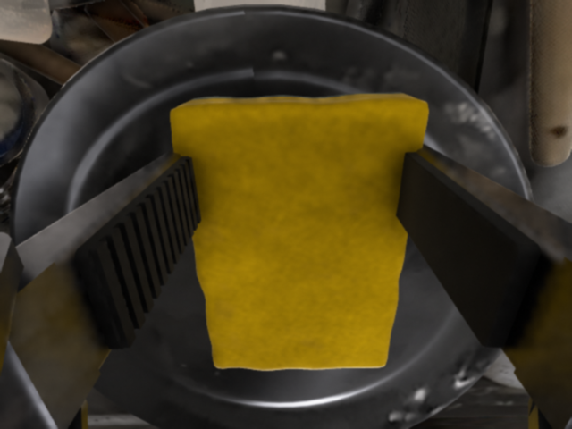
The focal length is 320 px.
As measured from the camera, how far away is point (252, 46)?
0.413ft

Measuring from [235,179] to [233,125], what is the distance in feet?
0.052

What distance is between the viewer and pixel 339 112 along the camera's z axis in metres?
0.085

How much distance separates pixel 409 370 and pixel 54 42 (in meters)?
0.344

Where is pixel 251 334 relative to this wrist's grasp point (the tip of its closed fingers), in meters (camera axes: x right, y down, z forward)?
(-0.017, 0.062, 0.011)

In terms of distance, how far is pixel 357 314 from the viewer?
0.116 meters

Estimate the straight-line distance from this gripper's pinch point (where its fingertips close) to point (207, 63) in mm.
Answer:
62

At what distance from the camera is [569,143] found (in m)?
0.136

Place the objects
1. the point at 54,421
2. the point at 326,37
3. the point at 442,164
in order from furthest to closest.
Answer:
the point at 326,37
the point at 442,164
the point at 54,421

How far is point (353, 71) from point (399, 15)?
0.400ft

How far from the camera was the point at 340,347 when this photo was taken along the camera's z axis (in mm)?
124

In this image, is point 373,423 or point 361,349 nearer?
point 361,349

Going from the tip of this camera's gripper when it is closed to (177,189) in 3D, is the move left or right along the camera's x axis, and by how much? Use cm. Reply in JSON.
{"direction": "left", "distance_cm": 3.1}

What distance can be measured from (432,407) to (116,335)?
0.214m

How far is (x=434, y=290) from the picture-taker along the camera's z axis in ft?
0.589

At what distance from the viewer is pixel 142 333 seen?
20.1 cm

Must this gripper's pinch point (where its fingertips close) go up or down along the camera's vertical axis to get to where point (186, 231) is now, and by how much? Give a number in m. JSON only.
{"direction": "down", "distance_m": 0.021}

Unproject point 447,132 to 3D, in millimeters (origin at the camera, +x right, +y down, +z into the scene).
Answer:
(70, -36, 138)

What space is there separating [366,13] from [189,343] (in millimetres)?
250

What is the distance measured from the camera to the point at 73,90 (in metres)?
0.130

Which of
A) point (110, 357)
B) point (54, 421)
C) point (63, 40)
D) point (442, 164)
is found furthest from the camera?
point (63, 40)

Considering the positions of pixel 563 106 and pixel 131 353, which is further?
pixel 131 353

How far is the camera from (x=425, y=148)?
89mm

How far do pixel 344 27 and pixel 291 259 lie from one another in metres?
0.087

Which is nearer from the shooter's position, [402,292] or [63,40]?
[402,292]

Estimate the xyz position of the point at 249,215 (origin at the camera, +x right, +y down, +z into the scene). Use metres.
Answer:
(-0.011, 0.000, 0.099)

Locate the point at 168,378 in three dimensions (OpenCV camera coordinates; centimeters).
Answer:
(-8.0, 11.2, 21.6)
